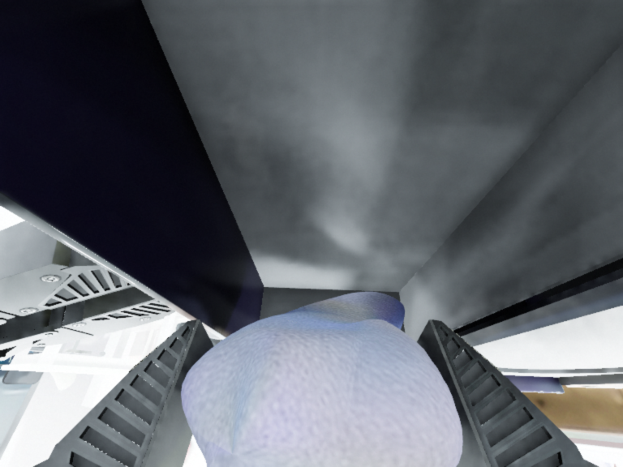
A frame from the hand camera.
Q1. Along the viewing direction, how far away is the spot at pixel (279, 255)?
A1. 18.3 centimeters.

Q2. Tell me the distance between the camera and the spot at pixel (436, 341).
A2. 8.9 centimeters.

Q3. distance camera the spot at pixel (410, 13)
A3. 6.4 centimeters.

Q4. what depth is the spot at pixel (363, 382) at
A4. 6.5 centimeters.

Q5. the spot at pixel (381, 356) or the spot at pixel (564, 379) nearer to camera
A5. The spot at pixel (381, 356).

